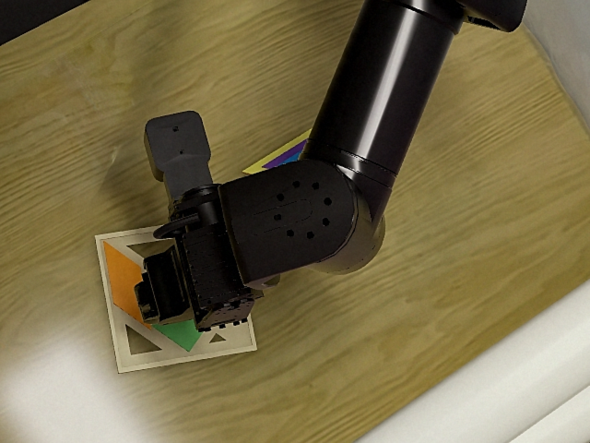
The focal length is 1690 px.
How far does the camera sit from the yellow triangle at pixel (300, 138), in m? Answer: 1.63 m.
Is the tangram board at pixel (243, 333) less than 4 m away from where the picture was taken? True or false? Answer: True.
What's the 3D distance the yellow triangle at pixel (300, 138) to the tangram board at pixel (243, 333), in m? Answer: 0.20 m.
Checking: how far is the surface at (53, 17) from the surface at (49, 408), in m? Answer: 0.73 m.
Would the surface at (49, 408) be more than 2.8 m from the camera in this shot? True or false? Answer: False.
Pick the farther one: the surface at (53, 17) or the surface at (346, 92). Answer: The surface at (53, 17).
